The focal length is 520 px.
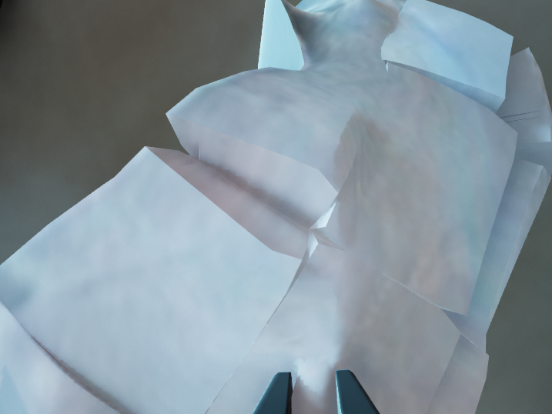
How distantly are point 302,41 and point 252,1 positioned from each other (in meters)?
0.171

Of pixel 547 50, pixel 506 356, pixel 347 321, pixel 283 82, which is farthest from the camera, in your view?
pixel 506 356

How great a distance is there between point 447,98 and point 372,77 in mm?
22

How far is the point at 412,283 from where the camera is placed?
0.117m

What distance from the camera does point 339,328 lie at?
10.8 centimetres

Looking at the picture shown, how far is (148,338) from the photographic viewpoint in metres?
0.117

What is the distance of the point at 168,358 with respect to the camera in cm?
11.6

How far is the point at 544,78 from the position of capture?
29.7 cm

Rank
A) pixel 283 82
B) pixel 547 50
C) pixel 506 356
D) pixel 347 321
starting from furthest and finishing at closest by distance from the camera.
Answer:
pixel 506 356, pixel 547 50, pixel 283 82, pixel 347 321

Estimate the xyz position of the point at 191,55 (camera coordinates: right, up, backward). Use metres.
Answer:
(-0.051, 0.091, -0.318)

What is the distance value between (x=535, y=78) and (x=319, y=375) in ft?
0.404

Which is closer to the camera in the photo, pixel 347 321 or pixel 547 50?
pixel 347 321

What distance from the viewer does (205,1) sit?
12.13 inches

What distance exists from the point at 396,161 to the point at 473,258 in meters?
0.032

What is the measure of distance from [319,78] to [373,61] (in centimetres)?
2.3

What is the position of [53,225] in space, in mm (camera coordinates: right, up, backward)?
(-52, -4, -125)

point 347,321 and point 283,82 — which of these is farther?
point 283,82

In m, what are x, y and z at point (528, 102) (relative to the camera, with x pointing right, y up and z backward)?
(0.080, 0.033, -0.161)

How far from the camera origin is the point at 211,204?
4.53 inches

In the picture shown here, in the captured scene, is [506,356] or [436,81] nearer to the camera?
[436,81]

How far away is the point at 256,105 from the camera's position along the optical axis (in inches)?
4.81

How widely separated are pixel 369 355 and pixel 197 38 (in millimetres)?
253

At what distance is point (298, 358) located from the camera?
105mm
